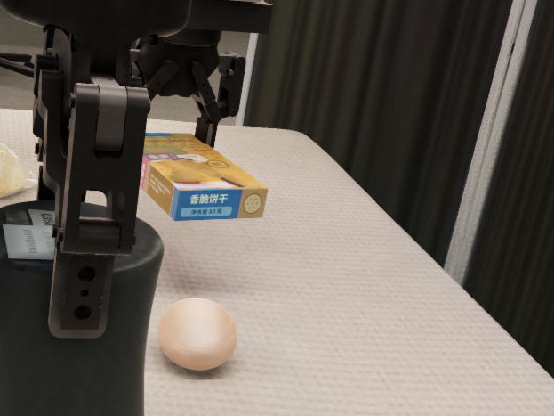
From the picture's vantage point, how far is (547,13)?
1.439m

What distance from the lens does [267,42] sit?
1.664 m

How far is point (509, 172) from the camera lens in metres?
1.508

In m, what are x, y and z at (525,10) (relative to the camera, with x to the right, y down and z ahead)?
(0.377, -0.304, 1.489)

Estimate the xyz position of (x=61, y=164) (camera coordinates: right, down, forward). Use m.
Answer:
(-0.079, -0.016, 0.339)

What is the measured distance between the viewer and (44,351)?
36.6 centimetres

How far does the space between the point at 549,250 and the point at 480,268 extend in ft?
0.665

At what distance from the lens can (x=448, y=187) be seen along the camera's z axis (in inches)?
63.66

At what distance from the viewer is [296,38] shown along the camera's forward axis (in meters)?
1.642

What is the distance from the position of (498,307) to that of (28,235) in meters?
1.218

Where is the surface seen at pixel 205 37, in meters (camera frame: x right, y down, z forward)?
(-0.064, -0.152, 0.837)

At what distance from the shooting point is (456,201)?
1619mm

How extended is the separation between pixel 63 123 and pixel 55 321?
75mm

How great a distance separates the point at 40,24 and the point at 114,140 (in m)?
0.056

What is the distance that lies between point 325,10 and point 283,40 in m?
0.094

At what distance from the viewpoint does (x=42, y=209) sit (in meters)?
0.411

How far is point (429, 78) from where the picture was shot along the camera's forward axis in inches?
62.16

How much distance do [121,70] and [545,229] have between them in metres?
1.153
